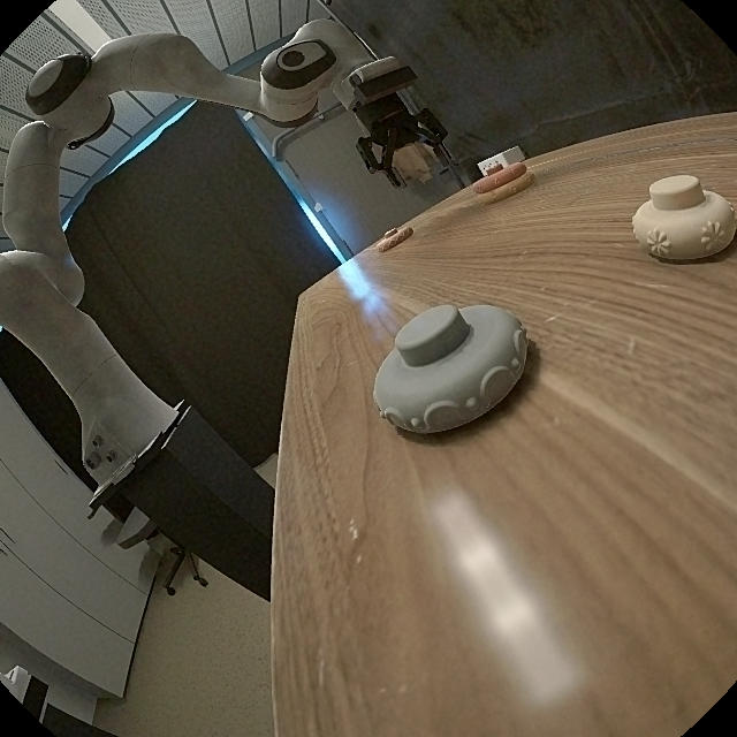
Q: If I'm looking through this camera, how far away is the spot at (630, 420) in cm? No need to be exact.
A: Roughly 6 cm from the viewpoint.
Q: Say whether the spot at (562, 113) sits closer to the lens than the spot at (229, 641) does. Answer yes or no.
A: yes
Q: Which one is deeper in the image, the spot at (312, 161) or the spot at (593, 362)?
A: That would be the spot at (312, 161).
Q: Between the spot at (562, 113) and the spot at (312, 161), how far is it in cm? No need to be exact.
A: Around 166 cm.
Q: What's the depth of the spot at (270, 481) in this frame in cm? No need to be exact.
A: The spot at (270, 481) sits about 201 cm away.
Q: What's the 3D distance the spot at (593, 362) to the spot at (511, 327) in cm? No need to be exact.
A: Roughly 3 cm in a straight line.
